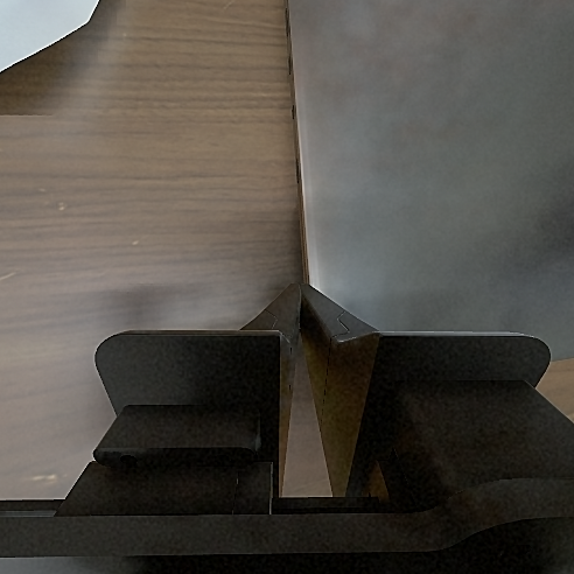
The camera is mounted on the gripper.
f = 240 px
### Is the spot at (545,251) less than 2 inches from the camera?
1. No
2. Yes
1. No

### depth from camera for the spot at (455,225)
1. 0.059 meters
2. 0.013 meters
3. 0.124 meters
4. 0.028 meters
3. 0.124 meters

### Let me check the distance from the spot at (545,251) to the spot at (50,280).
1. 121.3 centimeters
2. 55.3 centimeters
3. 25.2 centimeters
3. 25.2 centimeters

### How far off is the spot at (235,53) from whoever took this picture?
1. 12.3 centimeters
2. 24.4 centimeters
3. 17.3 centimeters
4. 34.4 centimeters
1. 12.3 centimeters

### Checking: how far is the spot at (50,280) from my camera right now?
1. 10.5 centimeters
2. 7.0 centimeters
1. 10.5 centimeters

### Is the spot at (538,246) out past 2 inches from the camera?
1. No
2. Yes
2. Yes

